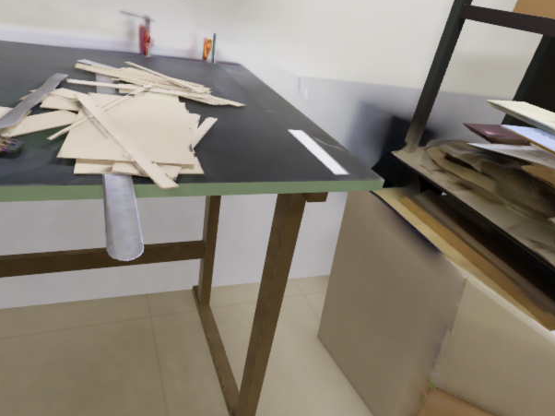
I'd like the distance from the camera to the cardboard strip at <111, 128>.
21.8 inches

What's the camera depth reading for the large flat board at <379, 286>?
41.3 inches

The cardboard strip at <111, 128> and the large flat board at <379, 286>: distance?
30.5 inches

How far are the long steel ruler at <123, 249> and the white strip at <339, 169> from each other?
13.8 inches

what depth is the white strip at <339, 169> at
23.8 inches

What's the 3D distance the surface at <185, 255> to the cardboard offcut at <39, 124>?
31.0 inches

